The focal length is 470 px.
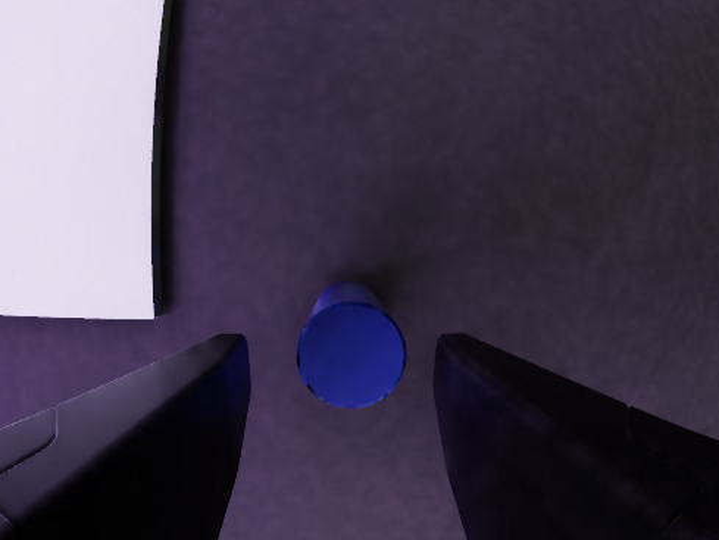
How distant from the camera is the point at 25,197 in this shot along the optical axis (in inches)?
4.13

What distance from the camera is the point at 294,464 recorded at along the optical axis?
4.60 inches

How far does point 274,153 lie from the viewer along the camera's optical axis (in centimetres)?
11.4

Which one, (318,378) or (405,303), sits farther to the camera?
(405,303)

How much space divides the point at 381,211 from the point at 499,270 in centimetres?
3.4

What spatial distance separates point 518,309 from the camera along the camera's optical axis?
118 mm

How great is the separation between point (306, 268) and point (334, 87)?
0.047m

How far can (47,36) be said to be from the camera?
10.3 cm

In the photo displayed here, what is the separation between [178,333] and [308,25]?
88 mm

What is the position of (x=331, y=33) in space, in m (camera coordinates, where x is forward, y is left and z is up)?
(0.113, 0.007, 0.062)

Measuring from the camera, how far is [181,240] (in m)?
0.113

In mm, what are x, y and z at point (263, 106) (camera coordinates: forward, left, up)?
(113, 24, 42)

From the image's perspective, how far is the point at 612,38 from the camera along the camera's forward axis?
11.6 centimetres

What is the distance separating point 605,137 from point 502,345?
6.5 cm

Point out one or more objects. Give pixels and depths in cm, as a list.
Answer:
- blue peg (350, 325): 6.6 cm

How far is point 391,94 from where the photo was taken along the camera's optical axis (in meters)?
0.114

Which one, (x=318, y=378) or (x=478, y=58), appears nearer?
(x=318, y=378)

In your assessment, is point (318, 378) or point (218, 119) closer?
point (318, 378)
